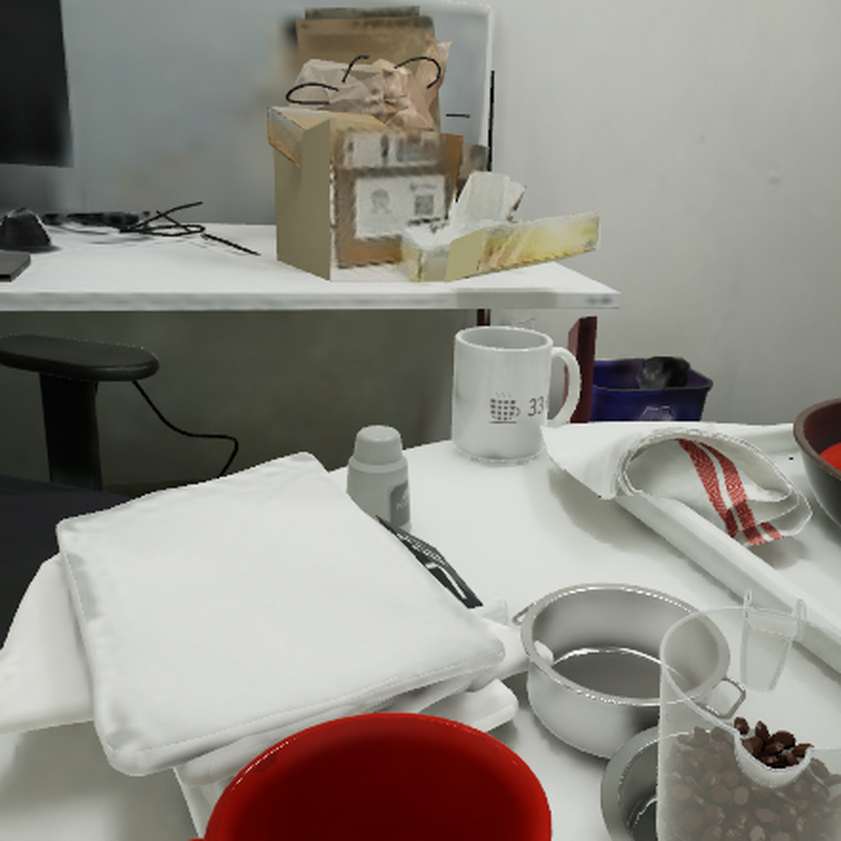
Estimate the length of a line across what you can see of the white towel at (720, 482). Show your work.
Physical size: about 20.7 cm
Edges: (559, 429), (812, 513)
Size in the image = sqrt((812 - 559)^2 + (513 - 429)^2) = 267 px
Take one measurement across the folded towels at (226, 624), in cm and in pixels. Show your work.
Physical size: about 14.4 cm
Edges: (89, 666), (423, 565)
Size in the image = sqrt((423 - 89)^2 + (666 - 565)^2) = 349 px
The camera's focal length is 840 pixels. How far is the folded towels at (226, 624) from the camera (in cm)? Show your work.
Distance = focal length * physical size / size in the image = 840 * 14.4 / 349 = 34.7 cm
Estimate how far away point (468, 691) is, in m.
0.384
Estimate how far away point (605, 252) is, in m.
2.288
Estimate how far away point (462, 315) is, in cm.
220.6
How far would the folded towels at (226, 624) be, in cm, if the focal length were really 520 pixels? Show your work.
Distance = focal length * physical size / size in the image = 520 * 14.4 / 349 = 21.5 cm
